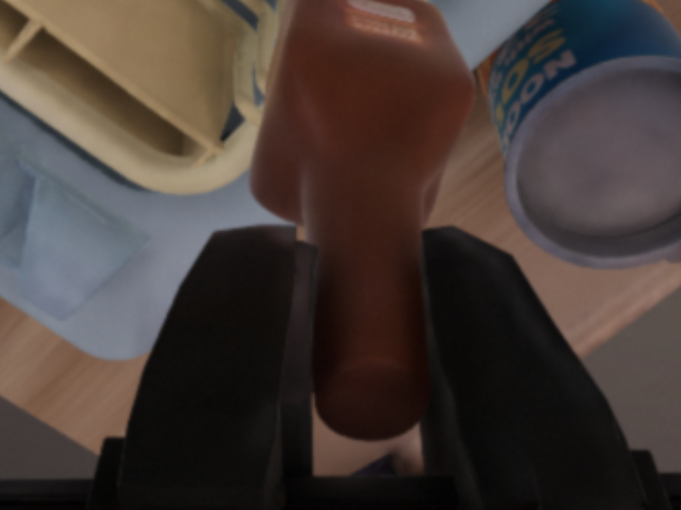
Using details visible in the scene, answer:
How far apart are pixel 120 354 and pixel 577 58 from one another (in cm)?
15.7

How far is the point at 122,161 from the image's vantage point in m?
0.261

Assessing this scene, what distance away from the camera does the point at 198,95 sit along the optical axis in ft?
0.867

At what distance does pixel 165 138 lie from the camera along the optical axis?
0.907ft

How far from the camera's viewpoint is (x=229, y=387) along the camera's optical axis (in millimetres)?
110

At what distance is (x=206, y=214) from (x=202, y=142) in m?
0.027

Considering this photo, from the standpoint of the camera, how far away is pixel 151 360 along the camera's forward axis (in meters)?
0.113

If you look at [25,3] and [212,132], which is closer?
[25,3]

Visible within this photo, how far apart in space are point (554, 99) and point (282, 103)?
0.114m

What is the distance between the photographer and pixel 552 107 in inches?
10.89

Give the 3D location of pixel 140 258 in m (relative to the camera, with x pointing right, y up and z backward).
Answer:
(-0.056, -0.001, -0.290)

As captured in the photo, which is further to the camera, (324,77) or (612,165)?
(612,165)

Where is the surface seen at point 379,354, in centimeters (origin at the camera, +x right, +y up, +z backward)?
(0.5, -1.2, -12.3)

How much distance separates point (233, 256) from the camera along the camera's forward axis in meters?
0.129

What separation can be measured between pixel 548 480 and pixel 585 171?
19.8 centimetres

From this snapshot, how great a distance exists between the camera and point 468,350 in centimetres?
11.9

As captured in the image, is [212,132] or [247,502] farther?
[212,132]
